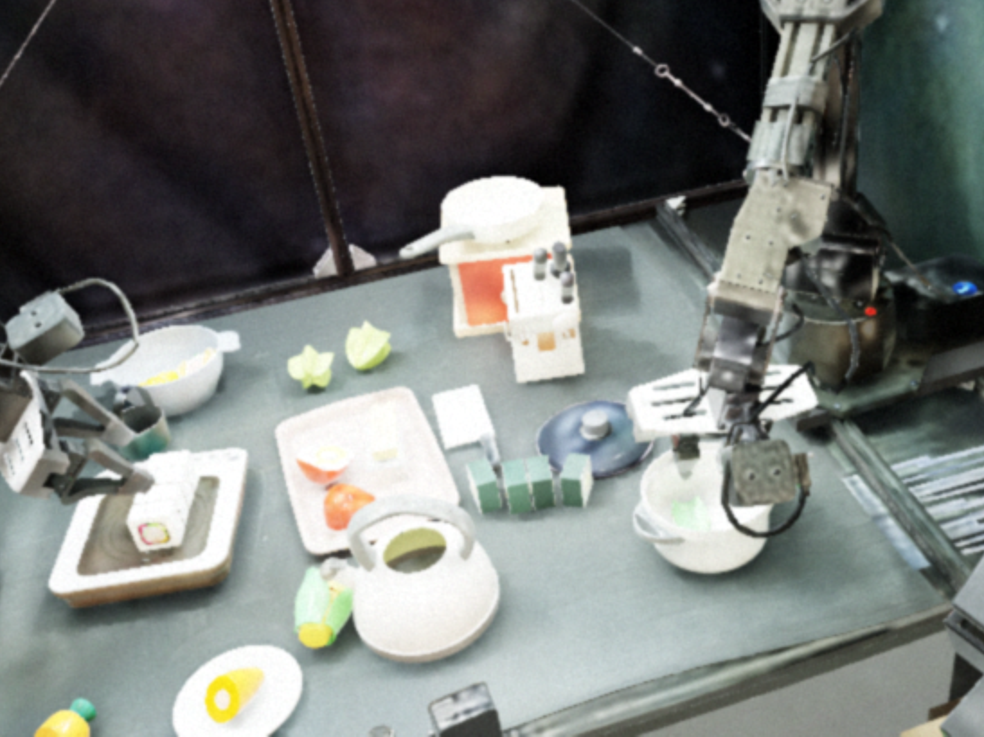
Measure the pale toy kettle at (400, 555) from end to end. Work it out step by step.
Actual size ≈ 14.4 cm
Edges: (366, 505), (463, 648)
Apparent size = √((463 − 366)² + (648 − 505)²) = 173 px
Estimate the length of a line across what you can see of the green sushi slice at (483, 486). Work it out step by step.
Actual size ≈ 5.0 cm
Edges: (477, 460), (490, 511)
Apparent size = √((490 − 477)² + (511 − 460)²) = 53 px
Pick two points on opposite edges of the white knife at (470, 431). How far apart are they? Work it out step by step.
Actual size ≈ 5.3 cm
Edges: (442, 439), (492, 426)
Apparent size = √((492 − 442)² + (439 − 426)²) = 52 px
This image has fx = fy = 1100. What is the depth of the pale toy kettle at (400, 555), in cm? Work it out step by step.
Distance from the camera = focal length × actual size ÷ apparent size = 1100 × 14.4 ÷ 173 = 91.6 cm
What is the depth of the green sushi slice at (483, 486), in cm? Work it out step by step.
Distance from the camera = focal length × actual size ÷ apparent size = 1100 × 5.0 ÷ 53 = 103.8 cm
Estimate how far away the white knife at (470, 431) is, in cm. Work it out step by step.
Distance from the camera = focal length × actual size ÷ apparent size = 1100 × 5.3 ÷ 52 = 112.1 cm
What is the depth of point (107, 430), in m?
0.98
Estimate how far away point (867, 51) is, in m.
1.24
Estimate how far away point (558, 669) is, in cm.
88.4
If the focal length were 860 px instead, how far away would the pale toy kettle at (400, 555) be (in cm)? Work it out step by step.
Distance from the camera = focal length × actual size ÷ apparent size = 860 × 14.4 ÷ 173 = 71.6 cm
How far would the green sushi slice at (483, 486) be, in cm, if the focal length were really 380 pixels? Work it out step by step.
Distance from the camera = focal length × actual size ÷ apparent size = 380 × 5.0 ÷ 53 = 35.8 cm
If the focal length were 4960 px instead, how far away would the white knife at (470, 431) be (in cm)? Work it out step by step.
Distance from the camera = focal length × actual size ÷ apparent size = 4960 × 5.3 ÷ 52 = 505.5 cm
